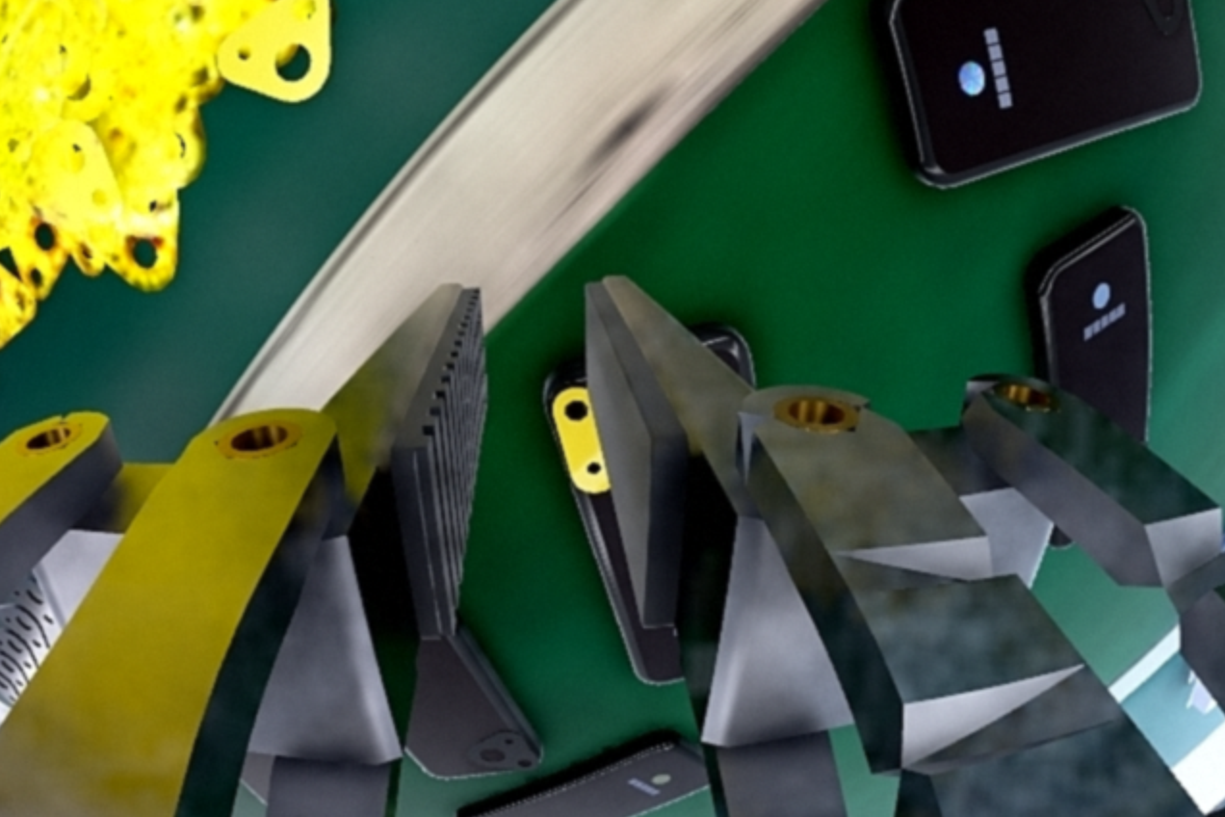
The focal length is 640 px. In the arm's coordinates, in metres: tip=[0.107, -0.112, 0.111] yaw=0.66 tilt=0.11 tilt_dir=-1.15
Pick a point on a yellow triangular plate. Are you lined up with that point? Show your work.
Yellow triangular plate: at (260, 31)
Spot straight below the gripper: (536, 288)
Offset right in the image ≈ -0.054 m
Offset up in the image ≈ 0.061 m
Image right, in the arm's axes = (cos(yaw), sin(yaw)) = (cos(0.66), sin(0.66)) = (0.790, 0.613)
Image up, in the arm's axes = (-sin(yaw), cos(yaw)) = (-0.613, 0.790)
Move = offset right × image right + offset up × image up = -0.054 × (0.790, 0.613) + 0.061 × (-0.613, 0.790) = (-0.080, 0.015) m
Goal = tip + move = (0.107, -0.112) + (-0.080, 0.015) = (0.027, -0.097) m
Distance to move = √((-0.080)² + 0.015²) = 0.081 m
Lined up (within 0.02 m)? 0.081 ≥ 0.02, so no
